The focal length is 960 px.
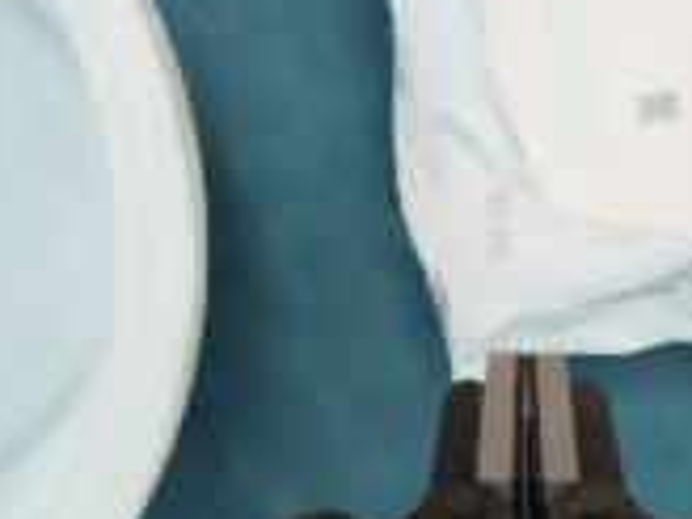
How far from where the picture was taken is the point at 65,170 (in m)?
0.29

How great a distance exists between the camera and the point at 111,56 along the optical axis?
200 millimetres

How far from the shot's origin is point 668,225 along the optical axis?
23.1 cm

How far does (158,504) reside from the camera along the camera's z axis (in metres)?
0.30

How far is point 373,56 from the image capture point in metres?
0.28

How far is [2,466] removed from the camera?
29.8cm

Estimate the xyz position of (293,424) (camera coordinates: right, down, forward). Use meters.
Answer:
(-0.014, 0.050, 0.299)

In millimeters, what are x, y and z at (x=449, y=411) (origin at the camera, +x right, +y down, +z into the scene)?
(17, 25, 154)

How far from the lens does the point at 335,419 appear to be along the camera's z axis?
29.8 centimetres

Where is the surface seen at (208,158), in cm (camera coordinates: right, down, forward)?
(-3.8, -3.0, 29.2)

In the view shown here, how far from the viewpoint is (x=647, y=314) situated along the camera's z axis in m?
0.26

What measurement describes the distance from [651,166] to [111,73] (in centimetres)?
12.5

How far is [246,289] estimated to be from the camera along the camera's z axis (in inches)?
11.63
